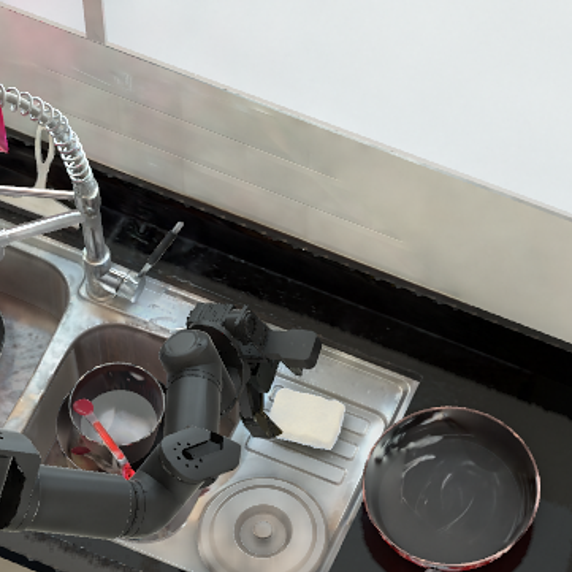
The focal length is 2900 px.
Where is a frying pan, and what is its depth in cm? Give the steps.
Location: (439, 499)
Edges: (383, 539), (540, 478)
Size in pixels = √((540 - 383)² + (539 - 478)²) = 168 px
Real size ≈ 24.3 cm
Distance = focal length · real size / size in pixels = 2900 · 24.3 / 168 = 419.5 cm
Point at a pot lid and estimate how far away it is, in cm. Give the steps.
Location: (252, 555)
Edges: (196, 536), (329, 536)
Size in pixels = 329 - 196 = 133 px
Real size ≈ 19.2 cm
Distance = focal length · real size / size in pixels = 2900 · 19.2 / 133 = 418.6 cm
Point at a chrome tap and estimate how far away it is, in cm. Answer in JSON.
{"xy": [113, 278], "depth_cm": 432.8}
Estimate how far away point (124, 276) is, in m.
4.328
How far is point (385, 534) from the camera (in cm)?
419.0
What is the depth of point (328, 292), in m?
4.390
